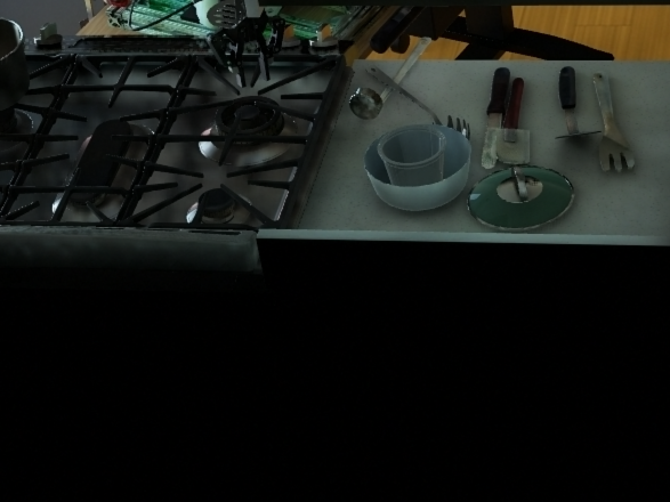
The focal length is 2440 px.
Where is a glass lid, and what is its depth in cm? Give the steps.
Position in the image: (499, 204)
Endpoints: (467, 197), (574, 197)
Apparent size = 574 - 467 = 107 px
Actual size ≈ 17.4 cm
Distance from the camera = focal length × actual size / apparent size = 2440 × 17.4 / 107 = 396.8 cm
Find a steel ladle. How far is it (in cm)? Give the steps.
Position in the image: (360, 105)
Endpoints: (354, 91), (383, 107)
Apparent size = √((383 - 354)² + (107 - 91)²) = 33 px
Actual size ≈ 5.6 cm
Distance from the camera = focal length × actual size / apparent size = 2440 × 5.6 / 33 = 414.1 cm
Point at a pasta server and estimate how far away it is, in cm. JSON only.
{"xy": [389, 83], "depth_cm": 425.5}
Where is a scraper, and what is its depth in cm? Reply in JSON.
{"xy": [509, 145], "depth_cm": 406.9}
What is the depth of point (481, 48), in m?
5.789
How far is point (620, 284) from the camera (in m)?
3.722
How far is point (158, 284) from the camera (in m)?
3.949
